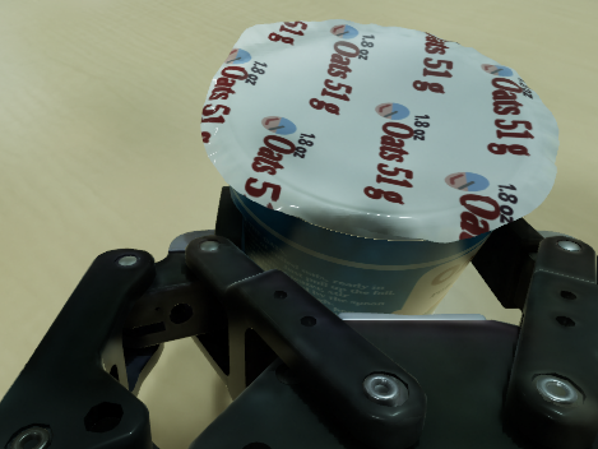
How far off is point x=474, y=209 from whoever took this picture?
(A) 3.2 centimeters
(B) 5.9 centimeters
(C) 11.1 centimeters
C
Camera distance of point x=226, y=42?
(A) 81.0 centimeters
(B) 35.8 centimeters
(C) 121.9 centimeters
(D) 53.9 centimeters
B
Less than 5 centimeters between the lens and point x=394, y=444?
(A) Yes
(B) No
B
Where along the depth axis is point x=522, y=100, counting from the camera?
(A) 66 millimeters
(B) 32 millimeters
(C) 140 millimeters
C
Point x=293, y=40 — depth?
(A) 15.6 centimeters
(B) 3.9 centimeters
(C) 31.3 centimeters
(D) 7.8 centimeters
A
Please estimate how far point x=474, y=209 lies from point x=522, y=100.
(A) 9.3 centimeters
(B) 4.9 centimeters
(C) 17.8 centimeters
B
